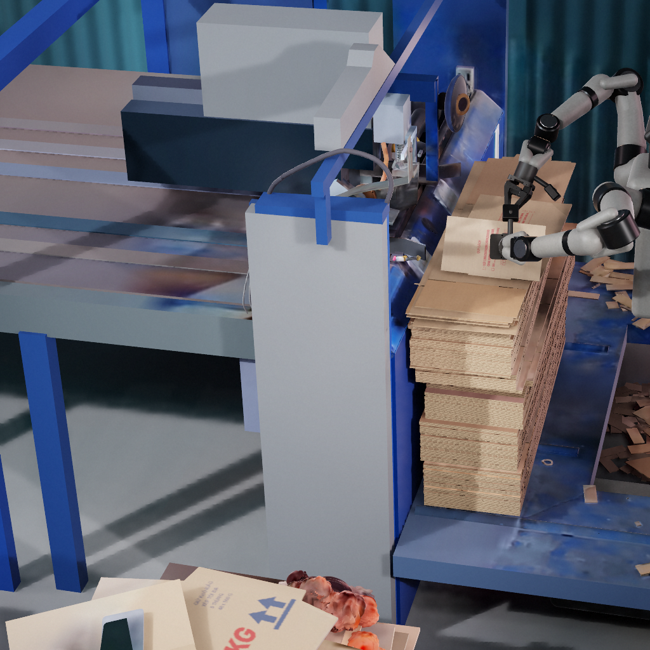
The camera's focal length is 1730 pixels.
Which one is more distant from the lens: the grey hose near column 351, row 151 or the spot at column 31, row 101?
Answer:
the spot at column 31, row 101
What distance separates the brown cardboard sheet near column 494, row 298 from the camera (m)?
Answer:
about 4.56 m
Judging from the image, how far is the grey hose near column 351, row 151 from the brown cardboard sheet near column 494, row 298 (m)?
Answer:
about 0.62 m
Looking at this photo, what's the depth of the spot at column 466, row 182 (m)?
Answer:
about 5.19 m
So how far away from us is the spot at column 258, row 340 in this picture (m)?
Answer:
about 4.50 m
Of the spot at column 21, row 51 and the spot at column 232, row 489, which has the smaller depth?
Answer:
the spot at column 21, row 51
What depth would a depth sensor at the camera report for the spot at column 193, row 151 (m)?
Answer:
about 4.98 m
